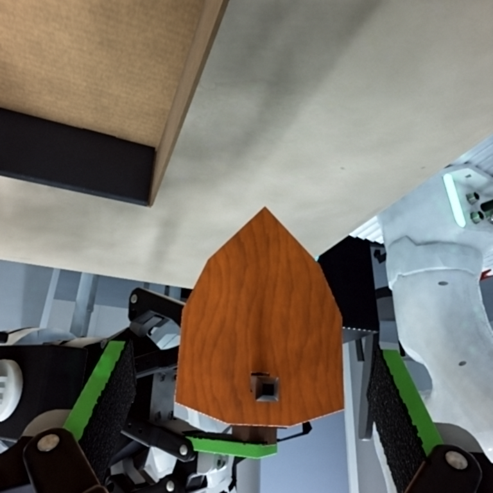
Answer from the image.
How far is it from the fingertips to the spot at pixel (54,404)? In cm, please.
15
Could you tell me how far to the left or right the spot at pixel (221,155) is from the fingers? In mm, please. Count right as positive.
-30
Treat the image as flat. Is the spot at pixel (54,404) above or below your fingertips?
below
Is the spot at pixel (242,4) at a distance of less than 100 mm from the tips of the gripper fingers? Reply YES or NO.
NO
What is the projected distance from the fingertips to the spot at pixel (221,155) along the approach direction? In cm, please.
22
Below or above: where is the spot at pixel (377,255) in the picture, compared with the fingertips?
above
